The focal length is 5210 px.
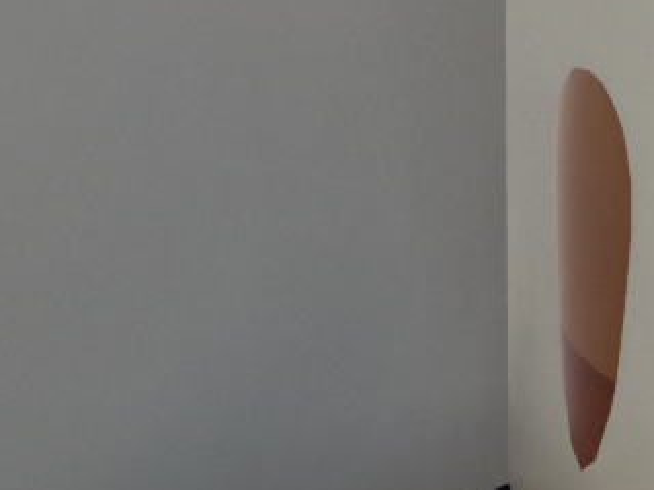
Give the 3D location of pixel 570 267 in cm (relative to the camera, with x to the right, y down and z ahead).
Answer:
(9.2, 0.9, 197.4)

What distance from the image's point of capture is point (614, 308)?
1954mm

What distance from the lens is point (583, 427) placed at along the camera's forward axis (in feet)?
6.598

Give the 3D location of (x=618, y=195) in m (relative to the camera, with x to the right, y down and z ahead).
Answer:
(0.107, -0.018, 1.924)

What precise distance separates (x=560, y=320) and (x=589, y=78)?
0.120m

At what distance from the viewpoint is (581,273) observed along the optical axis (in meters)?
1.966

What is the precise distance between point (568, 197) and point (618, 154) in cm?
4.6

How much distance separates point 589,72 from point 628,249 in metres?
0.067

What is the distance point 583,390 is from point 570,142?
0.109 meters

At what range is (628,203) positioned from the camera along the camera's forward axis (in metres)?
1.921

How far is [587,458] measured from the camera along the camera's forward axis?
2.018 meters

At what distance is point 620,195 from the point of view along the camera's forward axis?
192.3 centimetres

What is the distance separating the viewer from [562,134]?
195.3 centimetres

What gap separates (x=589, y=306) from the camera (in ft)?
6.457

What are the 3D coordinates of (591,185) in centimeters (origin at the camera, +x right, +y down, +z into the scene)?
(9.8, -2.2, 193.6)

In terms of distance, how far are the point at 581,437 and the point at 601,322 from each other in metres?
0.069

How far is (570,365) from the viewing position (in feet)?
6.575

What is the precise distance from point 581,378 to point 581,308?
0.034 meters
